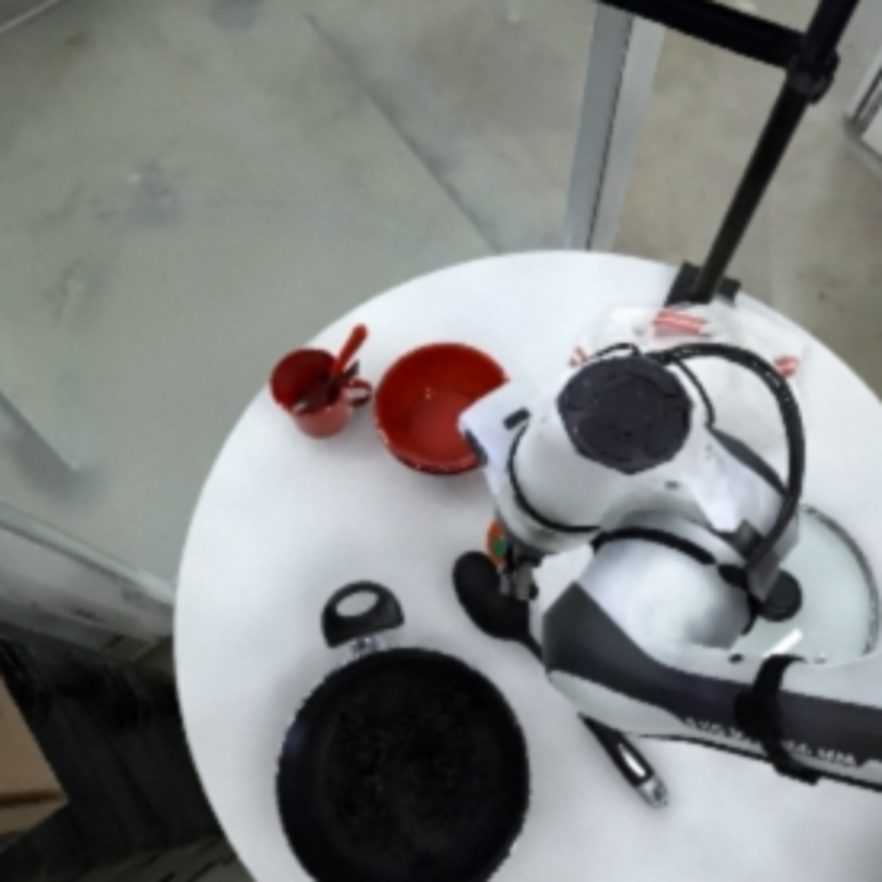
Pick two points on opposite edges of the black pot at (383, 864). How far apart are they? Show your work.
Actual size ≈ 25.6 cm
Edge pixels: (276, 763), (525, 817)
Apparent size = √((525 - 276)² + (817 - 763)²) = 255 px
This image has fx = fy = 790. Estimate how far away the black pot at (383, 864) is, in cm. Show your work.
Distance from the camera = focal length × actual size / apparent size = 790 × 25.6 / 255 = 79.3 cm
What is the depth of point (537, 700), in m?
0.866
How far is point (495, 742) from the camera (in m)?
0.850
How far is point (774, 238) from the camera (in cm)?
188.6
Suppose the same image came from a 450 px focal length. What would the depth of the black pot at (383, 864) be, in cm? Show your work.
Distance from the camera = focal length × actual size / apparent size = 450 × 25.6 / 255 = 45.2 cm
